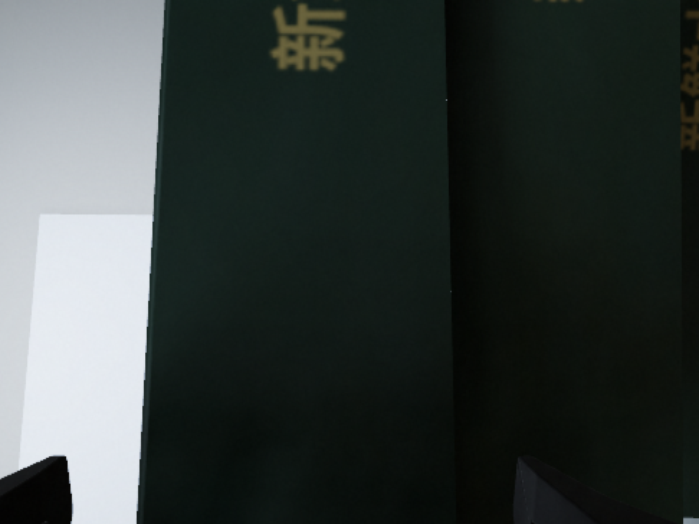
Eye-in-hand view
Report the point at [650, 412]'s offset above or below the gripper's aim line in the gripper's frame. down: 14 millimeters
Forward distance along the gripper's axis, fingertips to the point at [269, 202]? 40 millimeters
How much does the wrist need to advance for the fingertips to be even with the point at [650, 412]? 52 millimeters
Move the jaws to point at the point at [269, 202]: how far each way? left: 6 millimeters; up: 46 millimeters
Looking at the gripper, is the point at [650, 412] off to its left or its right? right
